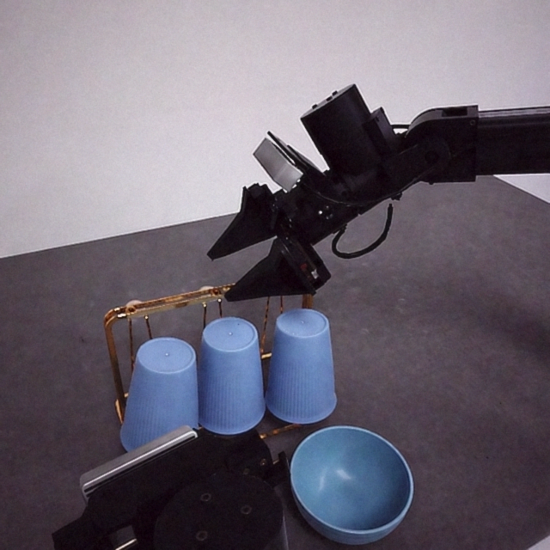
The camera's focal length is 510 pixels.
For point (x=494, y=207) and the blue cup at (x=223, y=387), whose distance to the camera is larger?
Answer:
Point (x=494, y=207), I'd say.
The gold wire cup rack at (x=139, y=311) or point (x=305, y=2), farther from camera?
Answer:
Point (x=305, y=2) is the farther one.
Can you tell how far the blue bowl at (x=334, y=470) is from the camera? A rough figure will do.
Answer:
The depth is 56 centimetres.
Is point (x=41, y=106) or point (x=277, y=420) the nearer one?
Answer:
The closer one is point (x=277, y=420).
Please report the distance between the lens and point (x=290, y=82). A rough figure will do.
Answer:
Looks like 100 centimetres.
